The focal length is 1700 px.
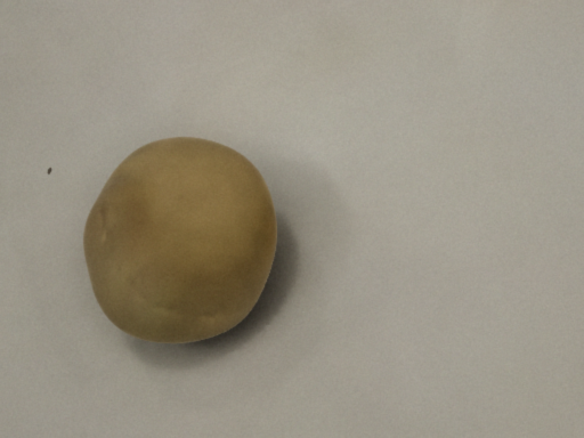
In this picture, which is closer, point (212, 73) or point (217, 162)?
point (217, 162)

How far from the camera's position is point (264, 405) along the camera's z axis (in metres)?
0.53

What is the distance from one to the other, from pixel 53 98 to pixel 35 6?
0.159 feet

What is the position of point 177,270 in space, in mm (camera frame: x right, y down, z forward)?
(-35, 16, 513)

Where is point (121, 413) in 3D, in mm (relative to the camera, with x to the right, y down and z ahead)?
(-54, 62, 537)

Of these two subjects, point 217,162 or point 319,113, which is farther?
point 319,113

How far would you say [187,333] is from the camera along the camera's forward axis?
526 mm

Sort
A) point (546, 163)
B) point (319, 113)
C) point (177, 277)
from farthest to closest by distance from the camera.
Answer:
point (319, 113)
point (546, 163)
point (177, 277)

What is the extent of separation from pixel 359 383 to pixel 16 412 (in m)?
0.11

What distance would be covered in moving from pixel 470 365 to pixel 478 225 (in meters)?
0.05

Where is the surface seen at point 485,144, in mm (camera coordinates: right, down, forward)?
(64, -25, 559)

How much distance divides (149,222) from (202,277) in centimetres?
2.3

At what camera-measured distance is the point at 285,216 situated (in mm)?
563

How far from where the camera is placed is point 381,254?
1.788 feet

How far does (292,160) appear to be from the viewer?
57.6 centimetres

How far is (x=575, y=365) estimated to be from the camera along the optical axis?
505 mm

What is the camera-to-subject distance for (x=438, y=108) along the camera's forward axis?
572 millimetres

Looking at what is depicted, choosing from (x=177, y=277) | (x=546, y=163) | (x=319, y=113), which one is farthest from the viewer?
(x=319, y=113)

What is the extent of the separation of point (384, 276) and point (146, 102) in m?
0.12

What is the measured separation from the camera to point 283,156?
578 millimetres

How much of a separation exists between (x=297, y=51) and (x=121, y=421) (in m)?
0.15

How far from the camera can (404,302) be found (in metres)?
0.53

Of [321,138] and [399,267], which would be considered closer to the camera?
[399,267]
